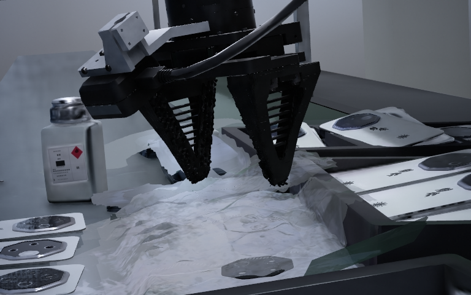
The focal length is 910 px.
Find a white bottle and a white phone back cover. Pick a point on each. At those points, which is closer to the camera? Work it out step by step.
White bottle: pixel (80, 151), depth ~ 92.4 cm
White phone back cover: pixel (5, 230), depth ~ 83.1 cm
Depths: 83.1 < 92.4
Closer: white phone back cover
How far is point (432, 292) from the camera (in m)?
0.511
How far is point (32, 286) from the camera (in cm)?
64.4
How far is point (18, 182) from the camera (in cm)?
108.2
